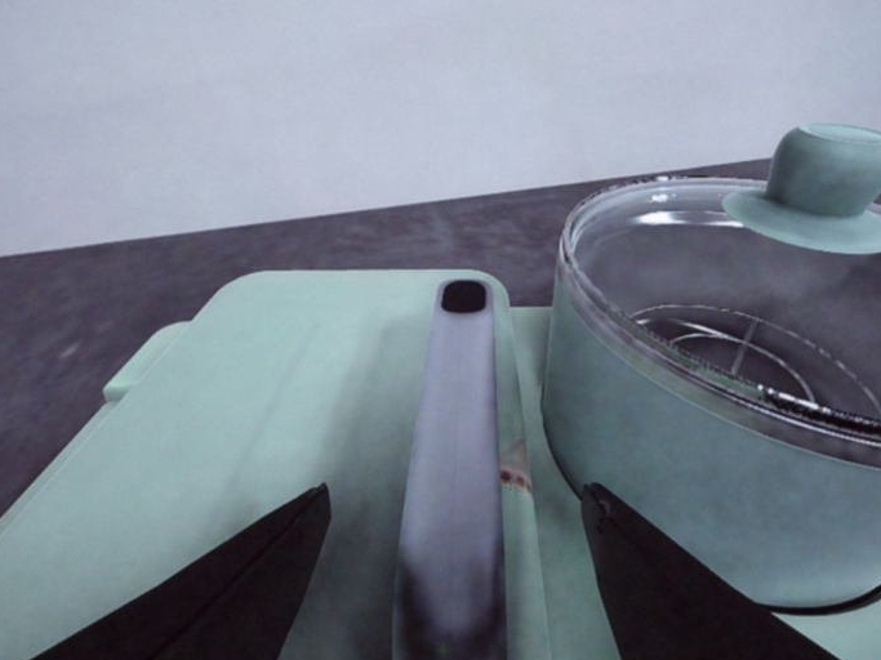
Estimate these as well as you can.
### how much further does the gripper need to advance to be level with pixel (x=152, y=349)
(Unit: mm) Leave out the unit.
110

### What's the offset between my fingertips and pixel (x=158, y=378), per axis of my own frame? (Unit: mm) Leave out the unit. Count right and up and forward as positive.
[-130, +1, +79]

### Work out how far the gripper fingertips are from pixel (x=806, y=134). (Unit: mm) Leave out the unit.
142

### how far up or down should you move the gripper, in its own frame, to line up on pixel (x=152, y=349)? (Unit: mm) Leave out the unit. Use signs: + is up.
+3

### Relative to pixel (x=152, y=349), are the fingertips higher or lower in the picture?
lower

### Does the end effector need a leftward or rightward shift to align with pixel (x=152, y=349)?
left

